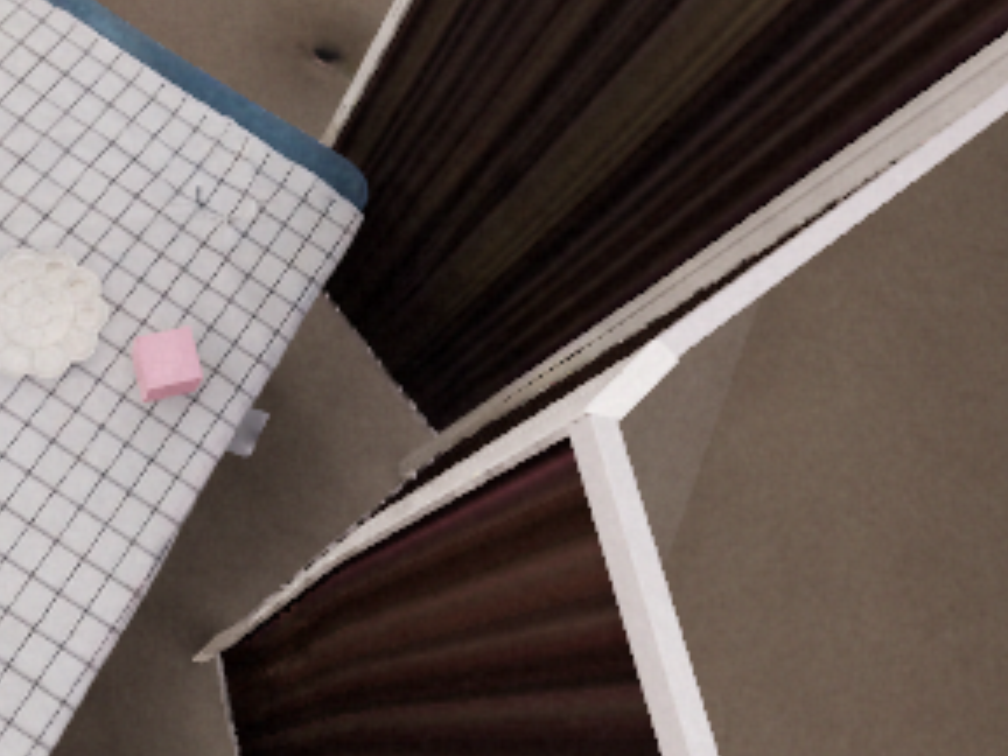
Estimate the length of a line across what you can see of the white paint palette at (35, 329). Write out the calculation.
True size: about 16.1 cm
Edges: (35, 252), (35, 373)
Size in the image = 373 - 252 = 121 px
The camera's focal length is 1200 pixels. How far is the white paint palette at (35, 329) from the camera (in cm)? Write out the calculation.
Distance = focal length * true size / size in the image = 1200 * 16.1 / 121 = 159.7 cm
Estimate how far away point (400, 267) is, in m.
1.94
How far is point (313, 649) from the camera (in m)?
1.24
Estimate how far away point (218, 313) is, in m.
1.63
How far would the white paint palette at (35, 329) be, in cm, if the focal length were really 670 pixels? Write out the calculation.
Distance = focal length * true size / size in the image = 670 * 16.1 / 121 = 89.1 cm
